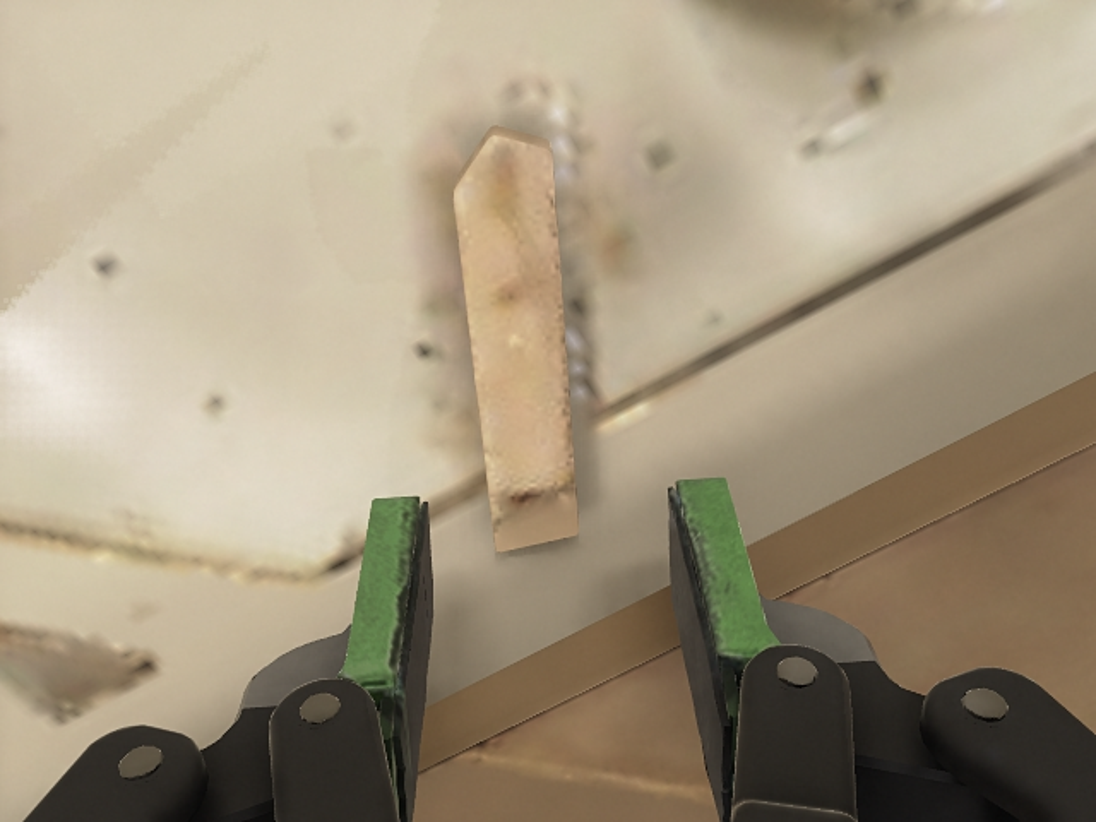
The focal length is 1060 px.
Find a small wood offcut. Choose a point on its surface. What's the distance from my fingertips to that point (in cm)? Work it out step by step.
Where the fingertips would meet: pixel (549, 544), depth ≈ 16.4 cm
Small wood offcut: pixel (531, 442), depth ≈ 20.7 cm
Ahead = object depth − fingertip depth = 20.7 − 16.4 = 4.3 cm
Right of the fingertips ≈ -0.3 cm
Down from the fingertips ≈ -1.4 cm
Straight-line distance = √(ahead² + right² + down²) = √(4.3² + (-0.3)² + (-1.4)²) = 4.5 cm
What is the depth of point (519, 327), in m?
0.20
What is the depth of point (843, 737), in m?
0.11
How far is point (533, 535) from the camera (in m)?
0.22
